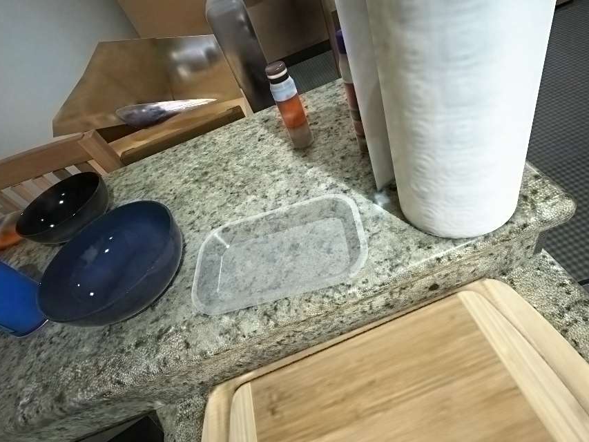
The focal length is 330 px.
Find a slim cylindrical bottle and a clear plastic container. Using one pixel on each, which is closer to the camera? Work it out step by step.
Slim cylindrical bottle: at (300, 139), depth ≈ 56.5 cm
Clear plastic container: at (339, 243), depth ≈ 41.6 cm
Comparison: 41.6 < 56.5
Answer: clear plastic container
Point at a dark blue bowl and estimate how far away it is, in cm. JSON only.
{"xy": [117, 277], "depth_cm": 48.5}
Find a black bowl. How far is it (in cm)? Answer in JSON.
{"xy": [67, 202], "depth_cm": 64.6}
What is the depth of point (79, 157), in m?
0.727
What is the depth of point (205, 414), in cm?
42.3
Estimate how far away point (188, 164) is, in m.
0.653
